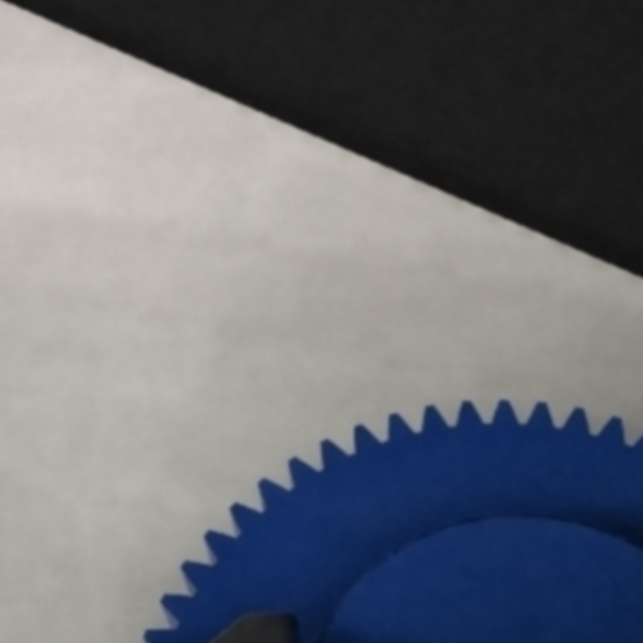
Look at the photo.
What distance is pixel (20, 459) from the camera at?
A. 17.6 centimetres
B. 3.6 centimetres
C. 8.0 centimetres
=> A
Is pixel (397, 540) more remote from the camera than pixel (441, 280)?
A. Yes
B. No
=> B
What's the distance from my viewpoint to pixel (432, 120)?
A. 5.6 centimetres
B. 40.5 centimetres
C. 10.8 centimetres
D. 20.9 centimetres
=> D
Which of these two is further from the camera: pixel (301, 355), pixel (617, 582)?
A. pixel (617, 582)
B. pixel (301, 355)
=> B
